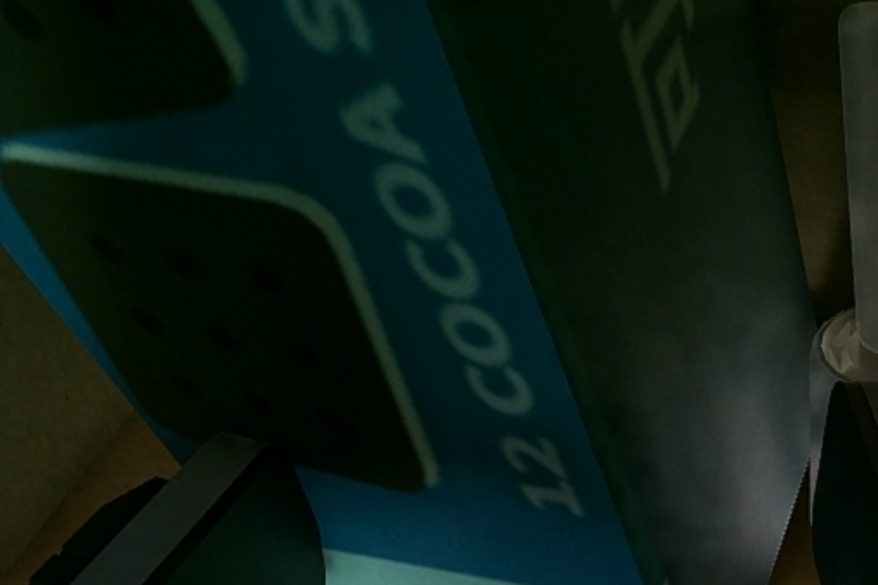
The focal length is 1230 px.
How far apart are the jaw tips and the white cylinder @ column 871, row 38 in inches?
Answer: 1.9
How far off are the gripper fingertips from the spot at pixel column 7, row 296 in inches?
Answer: 3.1
